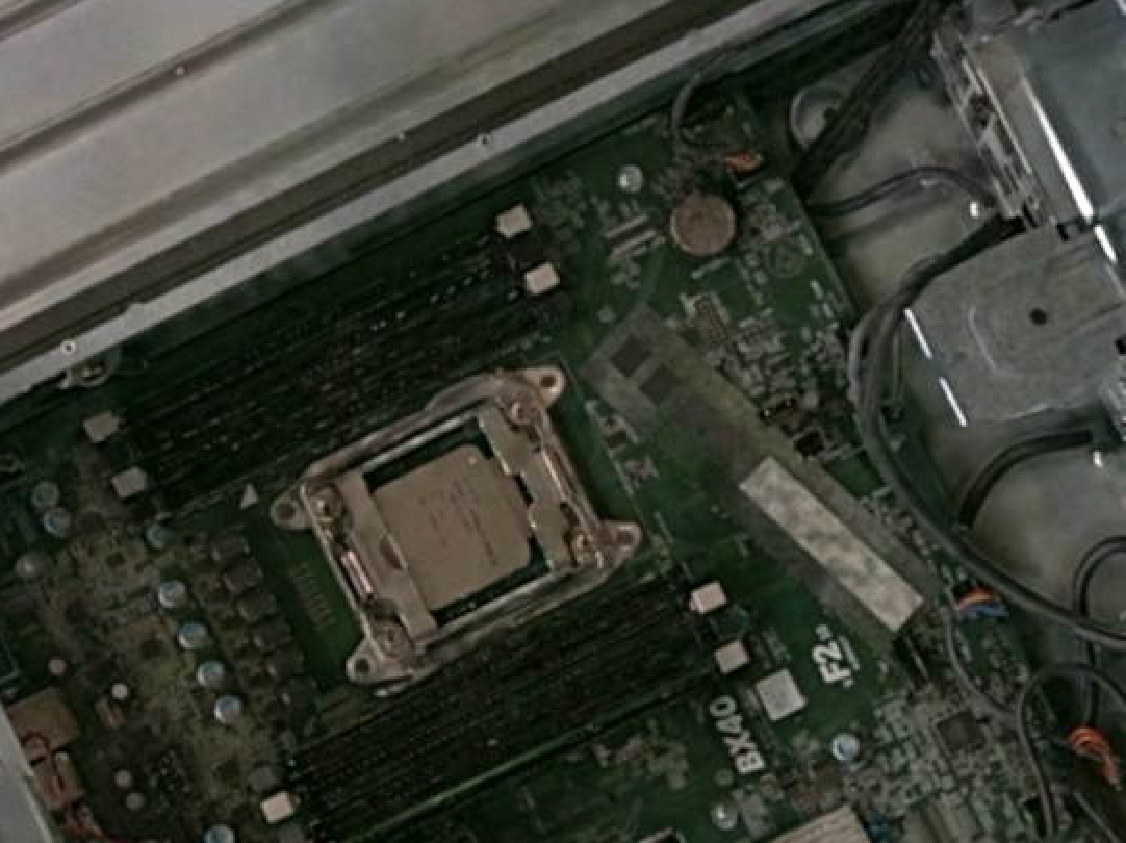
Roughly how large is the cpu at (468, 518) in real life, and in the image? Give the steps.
Real size ≈ 4.8 cm
Endpoints: (389, 558), (524, 491)
Size in the image = √((524 − 389)² + (558 − 491)²) = 151 px
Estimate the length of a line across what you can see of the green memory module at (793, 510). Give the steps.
Real size ≈ 13.3 cm
Endpoints: (608, 337), (913, 622)
Size in the image = √((913 − 608)² + (622 − 337)²) = 417 px
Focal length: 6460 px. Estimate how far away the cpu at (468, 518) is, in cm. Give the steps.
Depth = focal length × real size ÷ size in the image = 6460 × 4.8 ÷ 151 = 205.4 cm
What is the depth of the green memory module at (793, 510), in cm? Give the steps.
Depth = focal length × real size ÷ size in the image = 6460 × 13.3 ÷ 417 = 206.0 cm
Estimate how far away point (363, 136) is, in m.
2.097
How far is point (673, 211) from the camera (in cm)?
206.0
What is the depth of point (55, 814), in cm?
206.5
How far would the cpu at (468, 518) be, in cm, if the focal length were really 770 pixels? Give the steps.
Depth = focal length × real size ÷ size in the image = 770 × 4.8 ÷ 151 = 24.5 cm
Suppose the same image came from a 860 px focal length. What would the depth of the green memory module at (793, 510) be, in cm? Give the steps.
Depth = focal length × real size ÷ size in the image = 860 × 13.3 ÷ 417 = 27.4 cm
